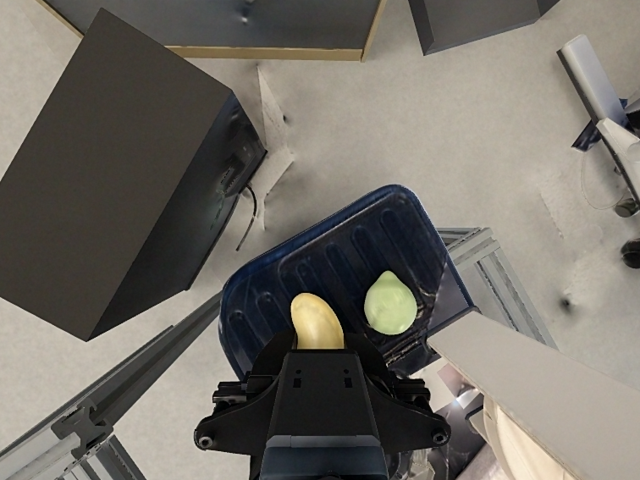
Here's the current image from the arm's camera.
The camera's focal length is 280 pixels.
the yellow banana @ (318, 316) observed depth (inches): 6.3
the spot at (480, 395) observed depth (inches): 8.6
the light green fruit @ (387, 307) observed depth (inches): 7.0
